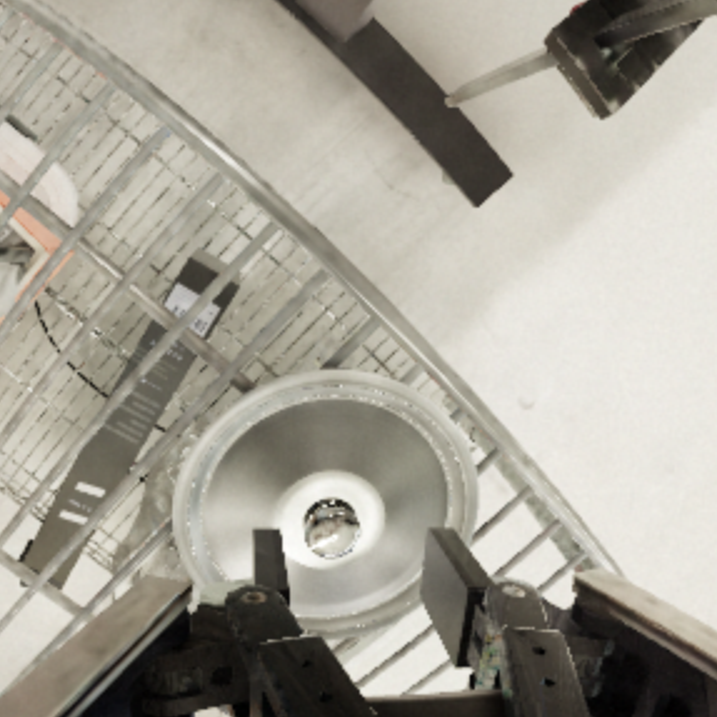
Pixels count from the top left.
nearer the camera, the spot at pixel (x=6, y=655) or the spot at pixel (x=470, y=585): The spot at pixel (x=470, y=585)
measured depth of the spot at pixel (x=710, y=48): 88.5 centimeters
farthest of the spot at pixel (x=268, y=660) and the spot at pixel (x=18, y=638): The spot at pixel (x=18, y=638)
